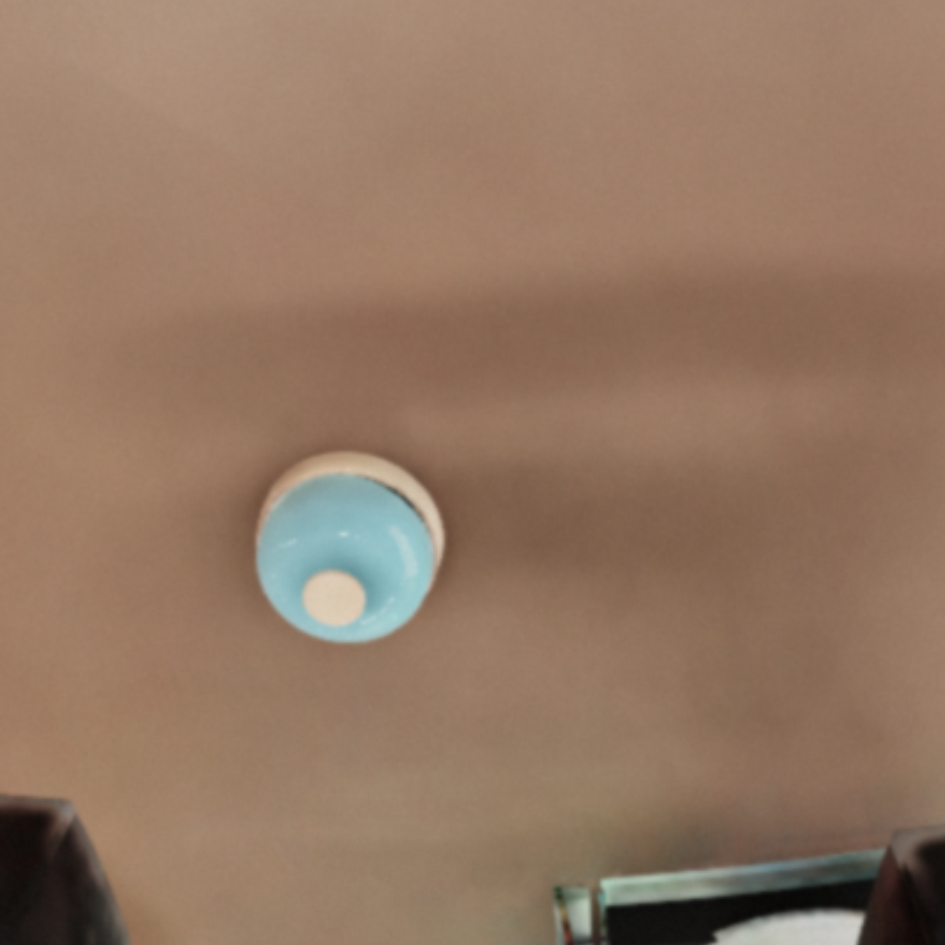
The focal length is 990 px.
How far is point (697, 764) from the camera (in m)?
0.40
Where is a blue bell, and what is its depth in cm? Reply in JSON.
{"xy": [322, 515], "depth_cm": 30.6}
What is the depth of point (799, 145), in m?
0.28
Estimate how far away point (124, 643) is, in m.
0.37
